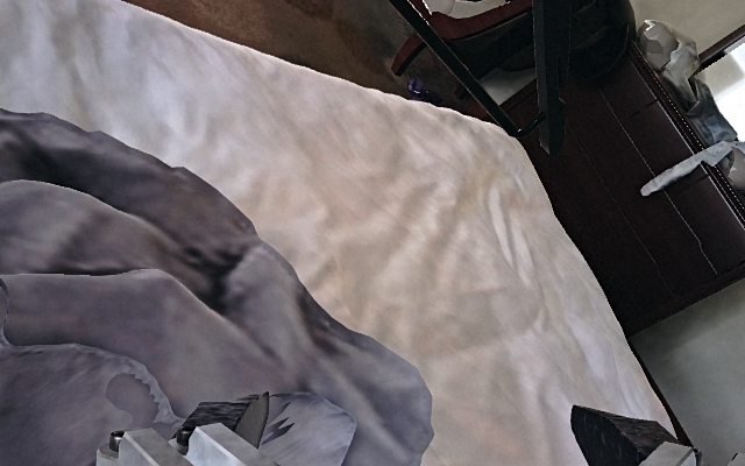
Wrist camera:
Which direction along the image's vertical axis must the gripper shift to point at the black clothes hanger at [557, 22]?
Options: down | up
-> up
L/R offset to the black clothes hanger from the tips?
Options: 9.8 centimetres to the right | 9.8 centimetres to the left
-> 9.8 centimetres to the right
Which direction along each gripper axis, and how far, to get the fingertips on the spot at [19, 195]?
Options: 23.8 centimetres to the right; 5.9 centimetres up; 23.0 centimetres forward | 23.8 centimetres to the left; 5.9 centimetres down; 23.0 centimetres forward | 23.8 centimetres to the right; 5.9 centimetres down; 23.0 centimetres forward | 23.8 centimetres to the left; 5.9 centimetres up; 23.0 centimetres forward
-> 23.8 centimetres to the left; 5.9 centimetres up; 23.0 centimetres forward
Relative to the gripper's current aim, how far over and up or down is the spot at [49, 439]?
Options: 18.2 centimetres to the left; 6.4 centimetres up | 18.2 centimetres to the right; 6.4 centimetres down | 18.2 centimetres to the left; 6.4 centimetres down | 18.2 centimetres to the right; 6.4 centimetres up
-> 18.2 centimetres to the left; 6.4 centimetres down
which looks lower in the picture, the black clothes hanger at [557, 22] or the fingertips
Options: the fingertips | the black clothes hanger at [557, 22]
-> the fingertips
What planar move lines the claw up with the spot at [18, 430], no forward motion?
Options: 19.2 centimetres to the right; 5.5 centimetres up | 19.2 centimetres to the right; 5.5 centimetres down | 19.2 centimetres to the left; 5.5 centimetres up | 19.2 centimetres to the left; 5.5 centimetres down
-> 19.2 centimetres to the left; 5.5 centimetres down
